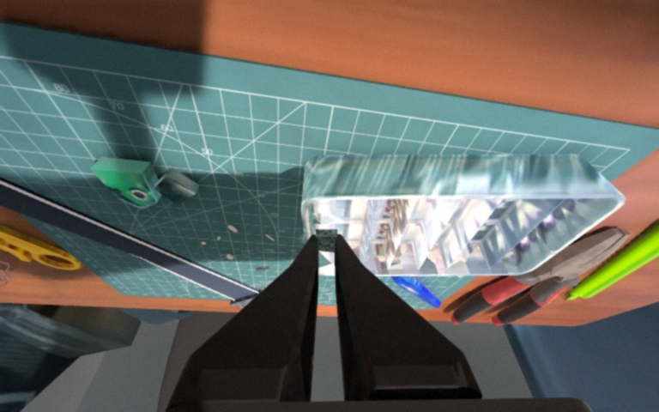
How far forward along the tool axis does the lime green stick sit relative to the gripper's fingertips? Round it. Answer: 3 centimeters
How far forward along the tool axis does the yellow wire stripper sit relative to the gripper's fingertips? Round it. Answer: 3 centimeters
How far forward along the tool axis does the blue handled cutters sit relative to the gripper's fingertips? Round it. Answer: 3 centimeters
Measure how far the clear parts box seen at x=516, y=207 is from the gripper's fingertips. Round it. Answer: 10 centimeters
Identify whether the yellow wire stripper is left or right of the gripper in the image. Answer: Left
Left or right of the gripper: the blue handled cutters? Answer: Right
